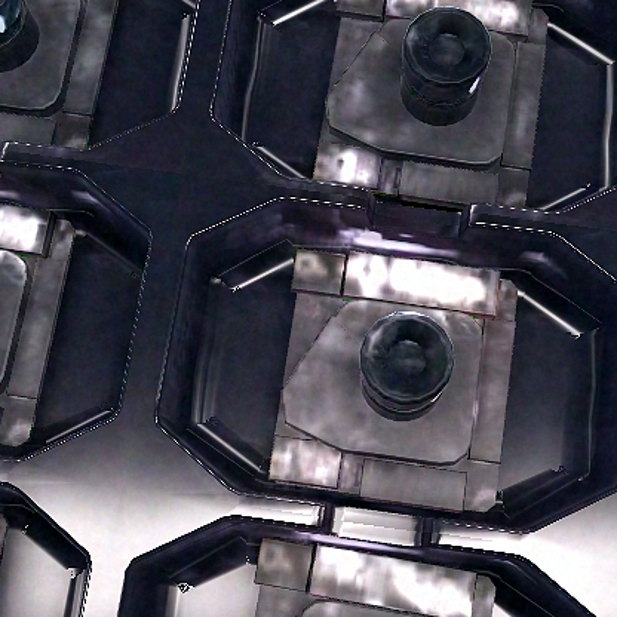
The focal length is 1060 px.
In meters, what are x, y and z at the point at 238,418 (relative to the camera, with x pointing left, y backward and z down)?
(0.012, -0.185, 0.019)

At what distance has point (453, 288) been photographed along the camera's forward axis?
0.593 ft

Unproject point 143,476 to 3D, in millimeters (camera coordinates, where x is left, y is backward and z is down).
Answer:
(26, -166, 26)

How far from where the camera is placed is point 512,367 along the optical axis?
18.5 cm

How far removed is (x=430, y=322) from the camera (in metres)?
0.161

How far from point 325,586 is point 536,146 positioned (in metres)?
0.088

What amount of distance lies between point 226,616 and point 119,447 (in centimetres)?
3.5

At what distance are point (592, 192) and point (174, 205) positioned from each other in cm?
7.6

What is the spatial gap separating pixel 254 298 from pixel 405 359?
0.039 metres

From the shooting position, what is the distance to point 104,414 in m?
0.186

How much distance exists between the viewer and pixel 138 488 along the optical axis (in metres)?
0.165

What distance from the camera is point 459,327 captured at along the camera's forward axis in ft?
0.586

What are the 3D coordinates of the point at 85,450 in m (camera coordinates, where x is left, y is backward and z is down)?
(0.035, -0.167, 0.022)

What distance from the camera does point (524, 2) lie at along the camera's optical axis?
7.57 inches

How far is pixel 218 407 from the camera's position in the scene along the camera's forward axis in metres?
0.186

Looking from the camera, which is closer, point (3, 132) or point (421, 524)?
point (421, 524)

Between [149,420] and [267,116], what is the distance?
0.064m

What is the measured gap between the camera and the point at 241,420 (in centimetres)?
18.5

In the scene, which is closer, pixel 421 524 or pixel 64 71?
pixel 421 524

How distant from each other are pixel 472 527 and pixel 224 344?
0.181 feet
